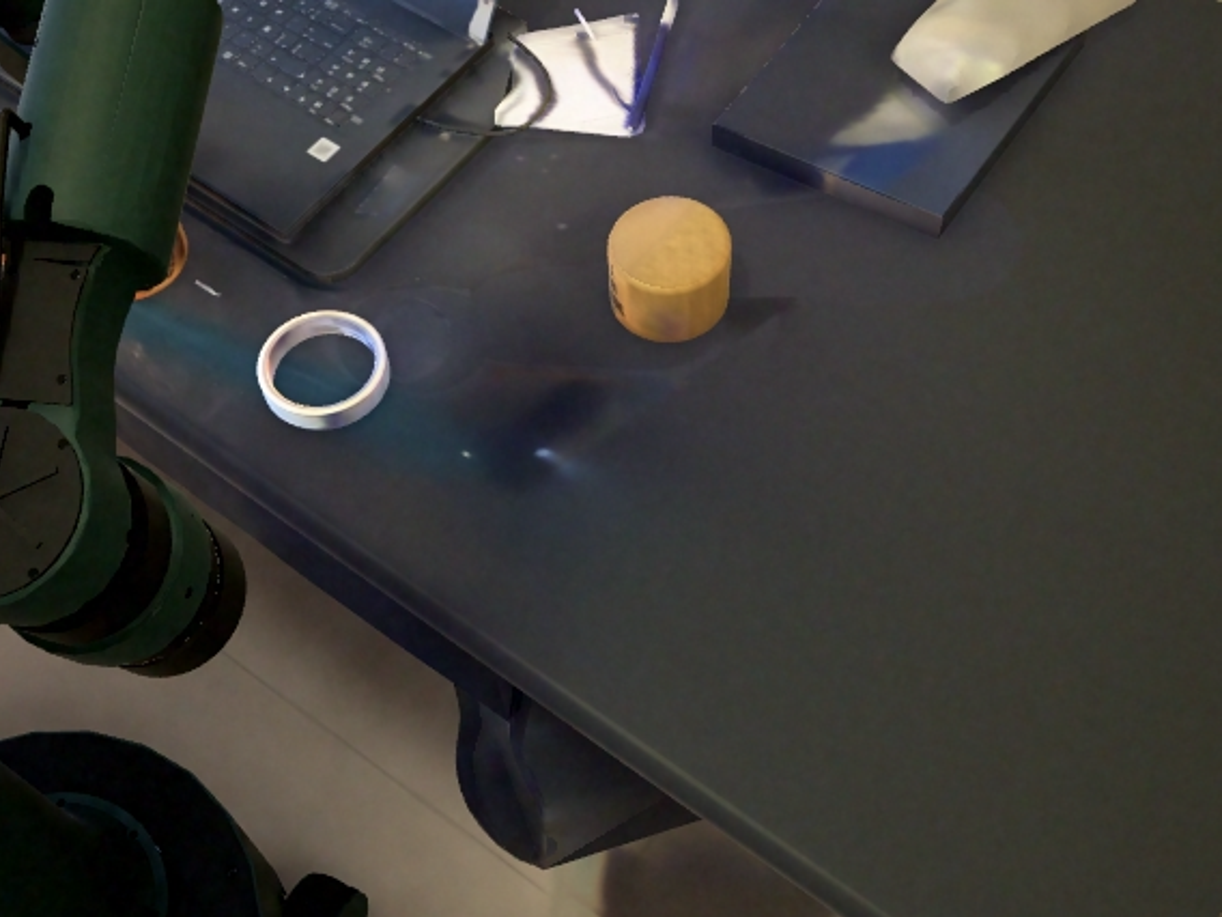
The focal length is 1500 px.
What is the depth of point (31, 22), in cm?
92.6
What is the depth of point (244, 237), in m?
1.151
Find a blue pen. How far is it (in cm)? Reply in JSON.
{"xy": [655, 57], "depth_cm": 121.2}
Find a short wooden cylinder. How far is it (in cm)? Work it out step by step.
Location: (689, 293)
Opposite edges: (670, 196), (670, 342)
Span in pixels = 342 - 196 = 146 px
Actual span ≈ 10.3 cm
Distance from the camera = focal length × actual span / span in pixels = 1500 × 10.3 / 146 = 105.8 cm
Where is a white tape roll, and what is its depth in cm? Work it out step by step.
Location: (274, 347)
Opposite edges: (258, 370), (389, 370)
Span in pixels = 389 - 258 = 131 px
Actual span ≈ 9.5 cm
Distance from the camera = focal length × actual span / span in pixels = 1500 × 9.5 / 131 = 108.8 cm
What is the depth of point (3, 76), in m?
1.245
